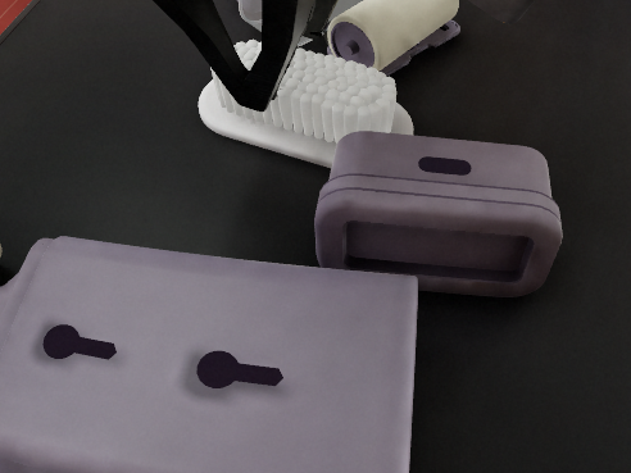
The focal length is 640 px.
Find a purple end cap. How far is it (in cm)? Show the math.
Pixel: (370, 218)
Edge pixels: (318, 203), (561, 226)
Span in pixels = √((561 − 318)² + (226 − 203)²) = 244 px
True span ≈ 7.0 cm
Depth = focal length × true span ÷ span in pixels = 640 × 7.0 ÷ 244 = 18.4 cm
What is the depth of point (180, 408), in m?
0.13
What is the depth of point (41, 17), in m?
0.32
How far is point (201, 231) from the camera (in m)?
0.22
